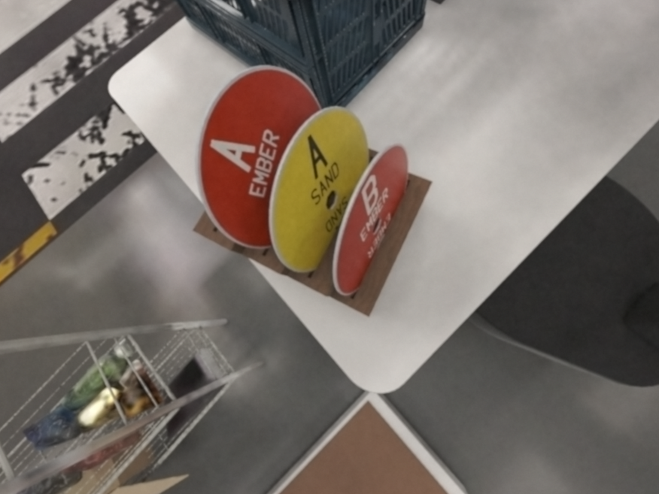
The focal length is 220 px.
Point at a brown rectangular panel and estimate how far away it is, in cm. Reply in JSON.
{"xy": [360, 459], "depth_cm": 79.5}
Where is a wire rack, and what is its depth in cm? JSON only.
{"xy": [22, 481], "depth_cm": 31.7}
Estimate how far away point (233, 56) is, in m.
0.32
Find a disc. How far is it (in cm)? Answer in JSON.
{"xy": [298, 243], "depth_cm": 15.3}
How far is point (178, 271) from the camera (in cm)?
109.0
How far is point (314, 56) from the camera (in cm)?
21.5
